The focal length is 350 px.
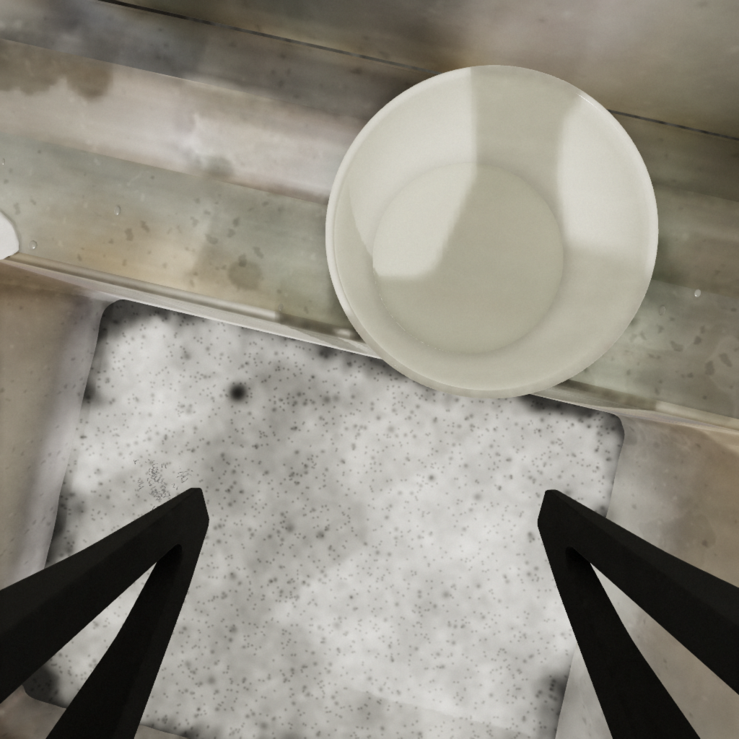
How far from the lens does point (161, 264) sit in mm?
144

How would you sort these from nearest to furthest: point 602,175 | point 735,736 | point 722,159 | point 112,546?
1. point 112,546
2. point 602,175
3. point 722,159
4. point 735,736

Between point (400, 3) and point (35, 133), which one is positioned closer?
point (400, 3)

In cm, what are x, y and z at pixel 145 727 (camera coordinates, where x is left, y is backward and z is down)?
(16.3, -25.7, 26.1)

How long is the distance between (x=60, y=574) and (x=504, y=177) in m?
0.16

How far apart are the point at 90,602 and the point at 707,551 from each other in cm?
25.8

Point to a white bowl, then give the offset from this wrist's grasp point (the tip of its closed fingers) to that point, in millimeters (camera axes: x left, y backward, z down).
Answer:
(434, 243), offset (-22, -19, -84)

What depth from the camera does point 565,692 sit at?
0.833 feet

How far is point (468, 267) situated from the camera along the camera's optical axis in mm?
124

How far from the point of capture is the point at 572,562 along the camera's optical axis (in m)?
0.09

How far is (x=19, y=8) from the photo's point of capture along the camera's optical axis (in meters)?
0.14

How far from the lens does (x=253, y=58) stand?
133 mm

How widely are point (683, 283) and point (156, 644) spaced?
0.683 feet

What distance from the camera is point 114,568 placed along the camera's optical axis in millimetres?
68

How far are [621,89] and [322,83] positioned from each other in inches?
4.14

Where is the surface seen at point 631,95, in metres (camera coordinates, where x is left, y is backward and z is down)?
(-0.091, -0.123, -0.095)

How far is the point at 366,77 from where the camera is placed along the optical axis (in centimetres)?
13.2

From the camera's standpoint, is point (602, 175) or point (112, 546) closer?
point (112, 546)
